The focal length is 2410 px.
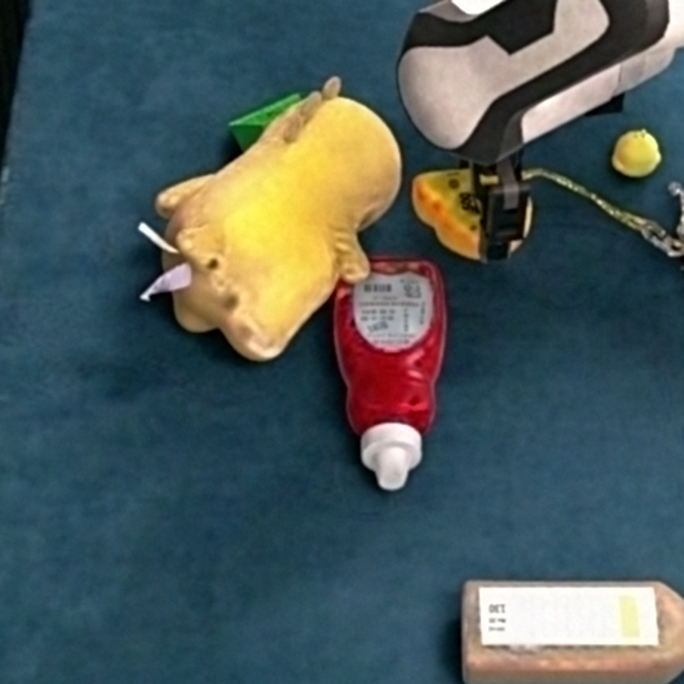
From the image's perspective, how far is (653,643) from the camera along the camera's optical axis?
150.7 cm

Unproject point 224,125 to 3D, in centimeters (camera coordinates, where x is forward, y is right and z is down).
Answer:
(183.8, -9.0, -16.5)

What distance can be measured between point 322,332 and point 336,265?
62mm

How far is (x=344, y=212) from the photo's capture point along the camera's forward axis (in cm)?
169.2

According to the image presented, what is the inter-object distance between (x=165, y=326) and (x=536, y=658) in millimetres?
383

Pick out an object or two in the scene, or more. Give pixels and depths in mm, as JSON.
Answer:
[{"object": "red ketchup bottle", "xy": [409, 326], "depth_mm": 1652}, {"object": "brown bottle", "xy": [502, 644], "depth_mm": 1507}, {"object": "yellow plush toy", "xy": [295, 247], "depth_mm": 1642}]

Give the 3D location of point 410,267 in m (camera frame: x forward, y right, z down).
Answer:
(1.684, 0.048, -0.052)

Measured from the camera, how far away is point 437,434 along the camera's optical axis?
65.21 inches

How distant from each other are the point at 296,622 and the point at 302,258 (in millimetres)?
248

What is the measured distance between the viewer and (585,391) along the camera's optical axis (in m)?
1.680

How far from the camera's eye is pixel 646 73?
145.1cm

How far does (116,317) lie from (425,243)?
9.09 inches

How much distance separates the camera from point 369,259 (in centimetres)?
168.9

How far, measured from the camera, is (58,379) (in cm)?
168.4

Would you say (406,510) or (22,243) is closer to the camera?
(406,510)

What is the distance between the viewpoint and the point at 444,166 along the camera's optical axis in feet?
5.947
